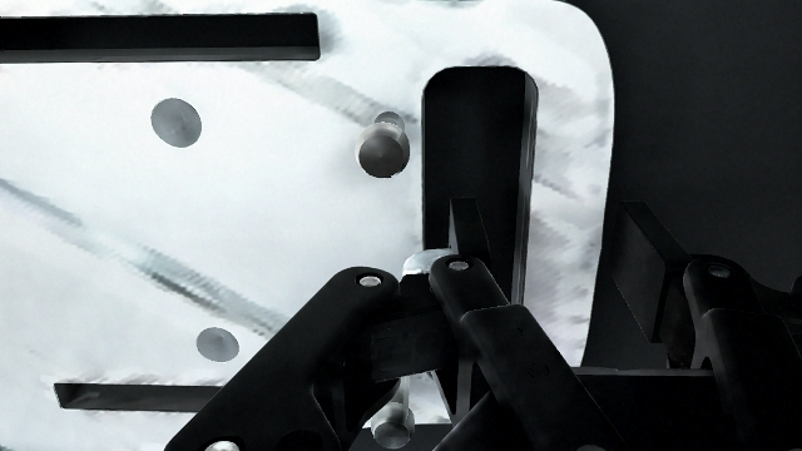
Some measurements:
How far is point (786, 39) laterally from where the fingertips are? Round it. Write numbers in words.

right six centimetres

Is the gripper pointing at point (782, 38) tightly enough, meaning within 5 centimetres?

nope

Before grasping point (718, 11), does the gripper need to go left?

nope

